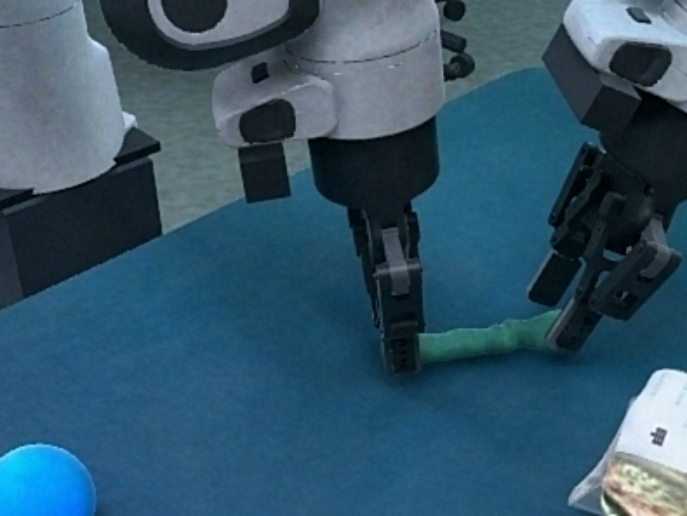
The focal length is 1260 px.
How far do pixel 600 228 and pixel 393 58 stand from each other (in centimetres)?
18.3

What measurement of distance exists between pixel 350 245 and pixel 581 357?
21.2cm

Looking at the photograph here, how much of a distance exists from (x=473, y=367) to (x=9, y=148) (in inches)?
17.61

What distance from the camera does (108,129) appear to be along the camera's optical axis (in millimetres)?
1079

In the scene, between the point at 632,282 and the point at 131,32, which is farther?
the point at 632,282

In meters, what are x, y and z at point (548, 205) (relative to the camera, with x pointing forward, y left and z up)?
(0.989, -0.160, 0.040)

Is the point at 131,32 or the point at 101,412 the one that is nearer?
the point at 131,32

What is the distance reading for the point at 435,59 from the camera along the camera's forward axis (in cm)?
69.2

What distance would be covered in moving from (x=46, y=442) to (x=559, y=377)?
322 millimetres

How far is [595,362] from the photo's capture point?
0.812 meters

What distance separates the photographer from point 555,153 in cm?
106.3

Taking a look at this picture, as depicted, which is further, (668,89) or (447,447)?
(447,447)

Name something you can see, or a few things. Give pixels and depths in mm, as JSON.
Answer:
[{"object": "blue ball", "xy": [30, 513], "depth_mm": 646}]

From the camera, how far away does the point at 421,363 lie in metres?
0.819

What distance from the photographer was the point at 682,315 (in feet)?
2.798

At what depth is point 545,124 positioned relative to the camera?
1.113m

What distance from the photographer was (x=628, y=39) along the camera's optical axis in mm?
688

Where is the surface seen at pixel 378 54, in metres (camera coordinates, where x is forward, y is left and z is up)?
(0.664, -0.018, 0.106)
